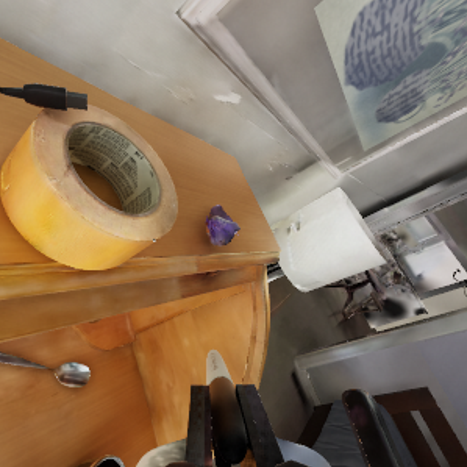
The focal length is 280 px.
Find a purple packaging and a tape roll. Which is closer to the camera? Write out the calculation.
Purple packaging: pixel (224, 231), depth ≈ 32.2 cm
Tape roll: pixel (80, 242), depth ≈ 17.0 cm
Depths: 17.0 < 32.2
Closer: tape roll
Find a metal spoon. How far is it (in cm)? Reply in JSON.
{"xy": [71, 377], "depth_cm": 53.6}
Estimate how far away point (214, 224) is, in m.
0.32
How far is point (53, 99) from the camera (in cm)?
17.3
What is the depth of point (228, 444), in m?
0.07
